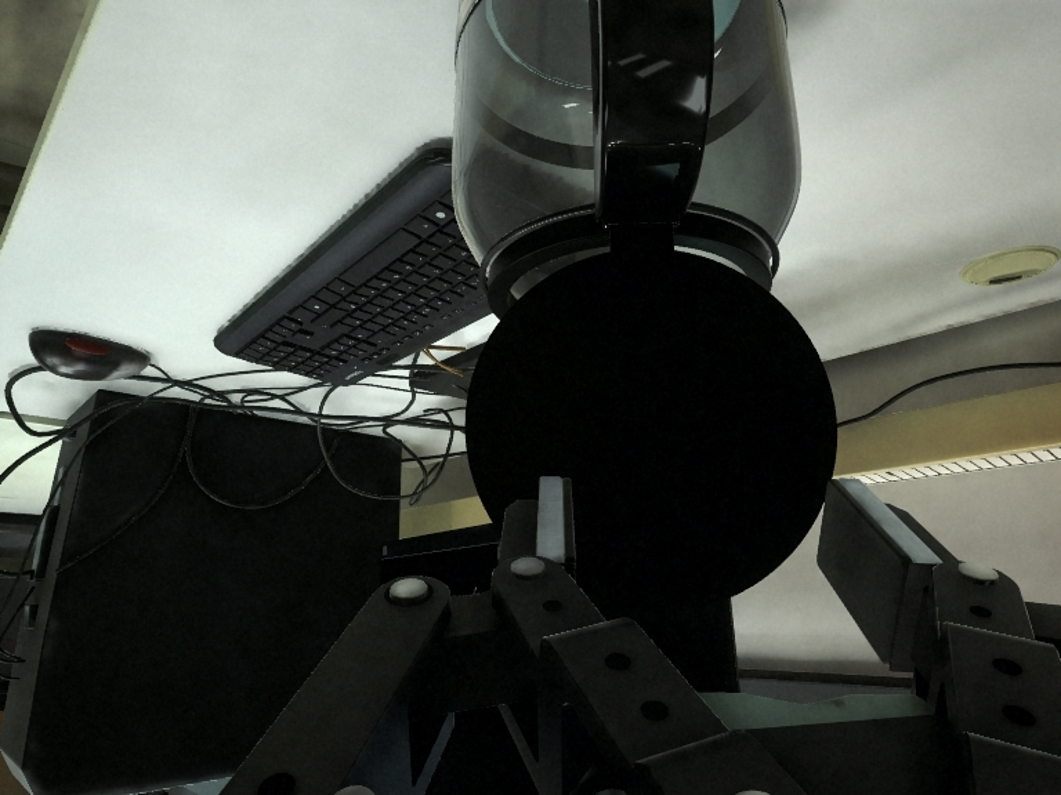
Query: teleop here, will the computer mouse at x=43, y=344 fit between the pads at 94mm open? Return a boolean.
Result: true
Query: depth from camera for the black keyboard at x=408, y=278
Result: around 586mm
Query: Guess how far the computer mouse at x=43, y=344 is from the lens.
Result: around 746mm
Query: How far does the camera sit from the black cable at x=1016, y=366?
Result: around 622mm
